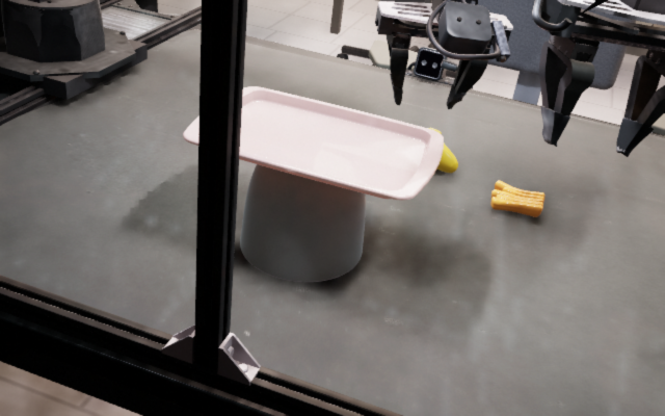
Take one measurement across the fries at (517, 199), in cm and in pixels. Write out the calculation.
Actual size ≈ 5.9 cm
Endpoints: (491, 194), (543, 204)
Size in pixels = √((543 − 491)² + (204 − 194)²) = 53 px
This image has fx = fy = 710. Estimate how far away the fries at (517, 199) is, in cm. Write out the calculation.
Depth = focal length × actual size ÷ size in pixels = 710 × 5.9 ÷ 53 = 79.0 cm
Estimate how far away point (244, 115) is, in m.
0.70
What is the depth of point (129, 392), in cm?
62.0
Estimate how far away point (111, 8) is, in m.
1.29
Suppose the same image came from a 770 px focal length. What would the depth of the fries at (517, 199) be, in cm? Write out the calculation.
Depth = focal length × actual size ÷ size in pixels = 770 × 5.9 ÷ 53 = 85.7 cm
